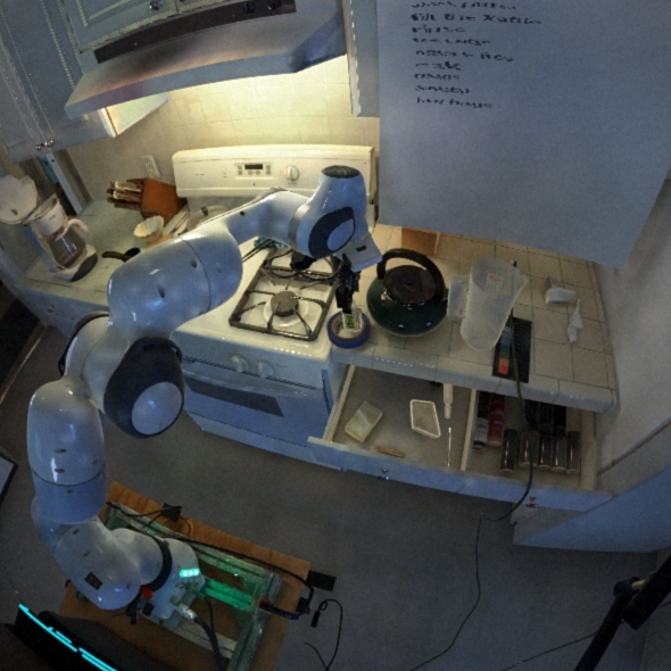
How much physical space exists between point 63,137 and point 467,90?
1.276m

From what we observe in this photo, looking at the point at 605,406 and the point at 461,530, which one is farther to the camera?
the point at 461,530

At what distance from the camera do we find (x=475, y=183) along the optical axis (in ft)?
2.491

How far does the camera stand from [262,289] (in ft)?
3.697

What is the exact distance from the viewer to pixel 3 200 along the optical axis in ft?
3.052

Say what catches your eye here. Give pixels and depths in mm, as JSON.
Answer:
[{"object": "translucent plastic pitcher", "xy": [499, 281], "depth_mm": 827}, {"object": "cabinet door", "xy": [18, 141], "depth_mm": 988}, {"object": "dark green kettle", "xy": [407, 315], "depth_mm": 870}, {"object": "stove grate", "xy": [308, 338], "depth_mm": 952}]

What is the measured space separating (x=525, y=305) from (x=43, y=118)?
1.697 metres

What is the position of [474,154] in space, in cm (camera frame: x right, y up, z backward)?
(29.8, 38.7, -70.5)

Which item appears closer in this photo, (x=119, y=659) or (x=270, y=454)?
(x=119, y=659)

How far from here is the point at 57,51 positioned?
26.35 inches

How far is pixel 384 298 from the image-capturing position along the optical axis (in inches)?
35.37

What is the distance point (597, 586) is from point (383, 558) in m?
1.047

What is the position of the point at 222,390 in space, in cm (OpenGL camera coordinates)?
(-39.1, -19.0, -125.3)

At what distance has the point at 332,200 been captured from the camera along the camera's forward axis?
600mm

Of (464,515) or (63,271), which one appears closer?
(63,271)

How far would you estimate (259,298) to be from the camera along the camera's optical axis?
3.638 feet

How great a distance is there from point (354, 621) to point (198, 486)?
38.16 inches

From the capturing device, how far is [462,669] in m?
1.061
